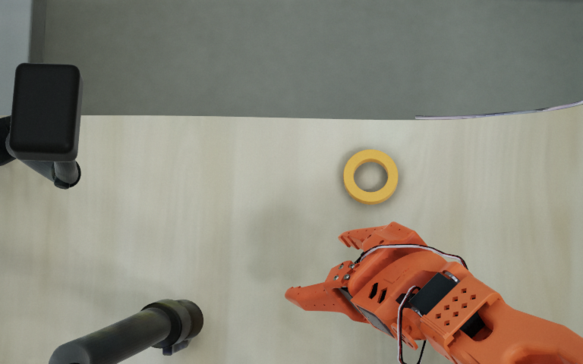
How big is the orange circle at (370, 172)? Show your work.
Actual span ≈ 4.3 cm
Edge pixels: (370, 149), (370, 204)
Apparent span = 204 − 149 = 55 px
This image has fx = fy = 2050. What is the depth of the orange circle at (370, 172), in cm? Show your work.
Distance from the camera = focal length × actual span ÷ apparent span = 2050 × 4.3 ÷ 55 = 160.3 cm
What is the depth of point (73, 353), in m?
1.232
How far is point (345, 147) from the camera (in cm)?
160.5
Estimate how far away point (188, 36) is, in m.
2.421
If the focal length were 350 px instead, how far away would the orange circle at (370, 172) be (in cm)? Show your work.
Distance from the camera = focal length × actual span ÷ apparent span = 350 × 4.3 ÷ 55 = 27.4 cm
